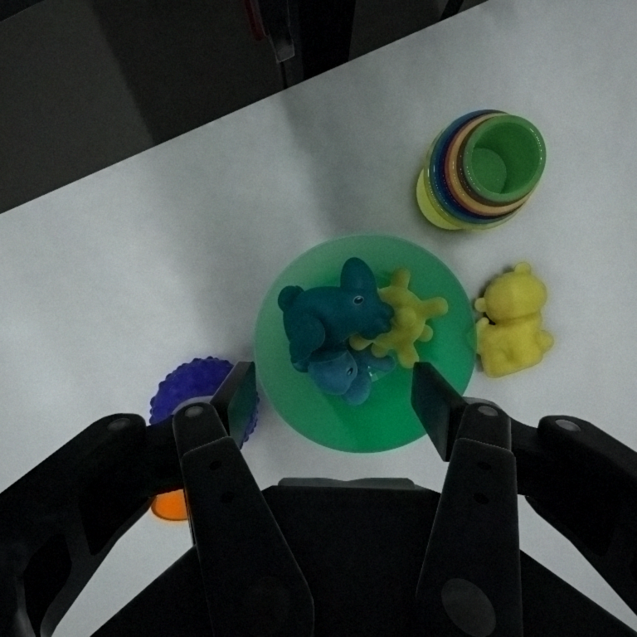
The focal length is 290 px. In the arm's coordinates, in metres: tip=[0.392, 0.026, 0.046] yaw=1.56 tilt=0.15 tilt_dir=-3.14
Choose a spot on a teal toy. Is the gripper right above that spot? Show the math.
Teal toy: pixel (357, 309)
Going straight down, the gripper lands at: (328, 345)
Error right in the picture: about 0.019 m
Error up in the picture: about 0.026 m
Picture right, in the arm's axes = (cos(yaw), sin(yaw)) = (cos(1.56), sin(1.56)) = (0.011, 1.000)
Picture up, in the arm's axes = (-sin(yaw), cos(yaw)) = (-1.000, 0.011)
Move = error right * picture right + error up * picture up = 0.019 * (0.011, 1.000) + 0.026 * (-1.000, 0.011) = (-0.026, 0.019) m
Goal = tip + move = (0.392, 0.026) + (-0.026, 0.019) = (0.366, 0.045) m
Length of the move = sqrt((-0.026)^2 + 0.019^2) = 0.032 m
Lined up (within 0.02 m)? 0.032 >= 0.02, so no
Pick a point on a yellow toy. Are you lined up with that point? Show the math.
Yellow toy: pixel (512, 295)
Going straight down, the gripper lands at: (328, 345)
Error right in the picture: about 0.155 m
Error up in the picture: about 0.033 m
Picture right, in the arm's axes = (cos(yaw), sin(yaw)) = (cos(1.56), sin(1.56)) = (0.011, 1.000)
Picture up, in the arm's axes = (-sin(yaw), cos(yaw)) = (-1.000, 0.011)
Move = error right * picture right + error up * picture up = 0.155 * (0.011, 1.000) + 0.033 * (-1.000, 0.011) = (-0.031, 0.155) m
Goal = tip + move = (0.392, 0.026) + (-0.031, 0.155) = (0.361, 0.181) m
Length of the move = sqrt((-0.031)^2 + 0.155^2) = 0.158 m
Lined up (within 0.02 m)? 0.158 >= 0.02, so no
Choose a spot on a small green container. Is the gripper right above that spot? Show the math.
Small green container: pixel (500, 168)
Going straight down, the gripper lands at: (328, 345)
Error right in the picture: about 0.134 m
Error up in the picture: about 0.130 m
Picture right, in the arm's axes = (cos(yaw), sin(yaw)) = (cos(1.56), sin(1.56)) = (0.011, 1.000)
Picture up, in the arm's axes = (-sin(yaw), cos(yaw)) = (-1.000, 0.011)
Move = error right * picture right + error up * picture up = 0.134 * (0.011, 1.000) + 0.130 * (-1.000, 0.011) = (-0.129, 0.135) m
Goal = tip + move = (0.392, 0.026) + (-0.129, 0.135) = (0.263, 0.161) m
Length of the move = sqrt((-0.129)^2 + 0.135^2) = 0.187 m
Lined up (within 0.02 m)? 0.187 >= 0.02, so no
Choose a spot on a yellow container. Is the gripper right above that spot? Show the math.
Yellow container: pixel (440, 221)
Going straight down, the gripper lands at: (328, 345)
Error right in the picture: about 0.099 m
Error up in the picture: about 0.097 m
Picture right, in the arm's axes = (cos(yaw), sin(yaw)) = (cos(1.56), sin(1.56)) = (0.011, 1.000)
Picture up, in the arm's axes = (-sin(yaw), cos(yaw)) = (-1.000, 0.011)
Move = error right * picture right + error up * picture up = 0.099 * (0.011, 1.000) + 0.097 * (-1.000, 0.011) = (-0.096, 0.100) m
Goal = tip + move = (0.392, 0.026) + (-0.096, 0.100) = (0.296, 0.126) m
Length of the move = sqrt((-0.096)^2 + 0.100^2) = 0.139 m
Lined up (within 0.02 m)? 0.139 >= 0.02, so no
